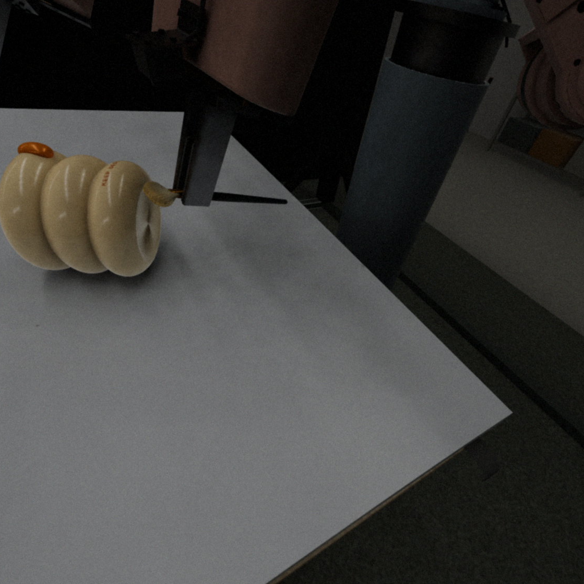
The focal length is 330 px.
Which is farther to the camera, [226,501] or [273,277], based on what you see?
[273,277]

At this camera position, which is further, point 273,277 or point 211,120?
point 273,277

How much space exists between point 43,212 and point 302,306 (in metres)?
0.232

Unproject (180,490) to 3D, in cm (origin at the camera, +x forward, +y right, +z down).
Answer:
(20.1, -7.0, 12.4)

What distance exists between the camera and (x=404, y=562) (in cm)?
69.4

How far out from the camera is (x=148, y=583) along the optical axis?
167mm

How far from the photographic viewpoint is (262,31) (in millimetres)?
184

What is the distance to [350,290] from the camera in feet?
1.216

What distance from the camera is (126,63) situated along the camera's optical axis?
4.149 feet

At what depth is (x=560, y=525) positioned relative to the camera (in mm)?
792

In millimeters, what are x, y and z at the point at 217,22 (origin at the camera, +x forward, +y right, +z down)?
(203, -44, -160)

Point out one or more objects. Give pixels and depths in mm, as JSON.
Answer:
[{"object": "cream ribbed jar", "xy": [76, 205], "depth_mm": 265}]

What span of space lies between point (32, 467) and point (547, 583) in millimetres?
1054

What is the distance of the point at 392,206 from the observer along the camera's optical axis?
2.042 ft

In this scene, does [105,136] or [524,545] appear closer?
[105,136]

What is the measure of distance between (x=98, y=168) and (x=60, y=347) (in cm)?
15.2

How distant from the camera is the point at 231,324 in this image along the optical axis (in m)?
0.308

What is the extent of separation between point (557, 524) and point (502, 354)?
53.2 centimetres
